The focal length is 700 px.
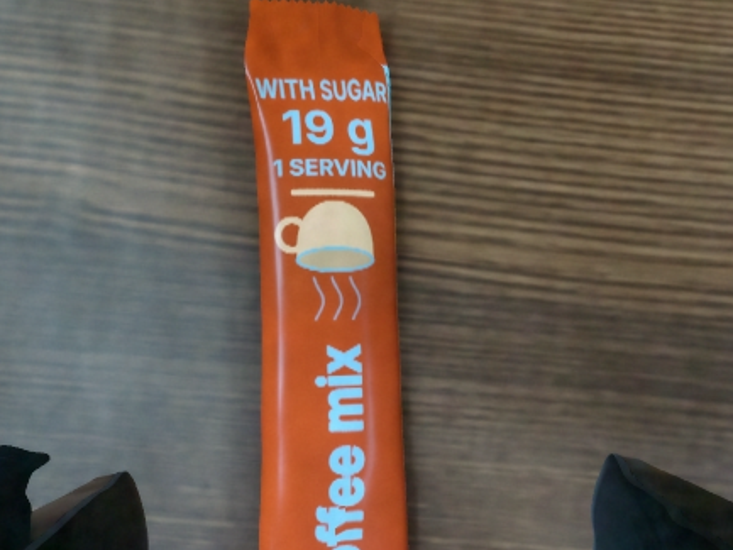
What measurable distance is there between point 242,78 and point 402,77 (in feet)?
0.117

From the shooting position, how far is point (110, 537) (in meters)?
0.072

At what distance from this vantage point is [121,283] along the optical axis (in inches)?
5.86

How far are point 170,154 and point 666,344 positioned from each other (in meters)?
0.114

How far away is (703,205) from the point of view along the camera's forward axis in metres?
0.155

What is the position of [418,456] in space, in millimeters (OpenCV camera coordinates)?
(11, 37, 147)

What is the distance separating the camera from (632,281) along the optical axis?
152 millimetres

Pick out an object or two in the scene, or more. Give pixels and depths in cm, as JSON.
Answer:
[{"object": "stick sachet", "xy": [322, 506], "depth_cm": 13.4}]

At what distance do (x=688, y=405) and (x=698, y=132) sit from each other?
0.059 metres

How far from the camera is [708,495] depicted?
0.066 meters

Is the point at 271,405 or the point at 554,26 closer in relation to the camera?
the point at 271,405

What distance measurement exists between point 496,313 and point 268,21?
3.09 inches

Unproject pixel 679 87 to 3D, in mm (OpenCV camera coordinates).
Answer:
(70, -42, 158)

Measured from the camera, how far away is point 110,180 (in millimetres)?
151

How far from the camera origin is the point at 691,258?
0.154m

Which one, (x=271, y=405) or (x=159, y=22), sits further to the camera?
(x=159, y=22)

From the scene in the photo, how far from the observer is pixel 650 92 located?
158 mm
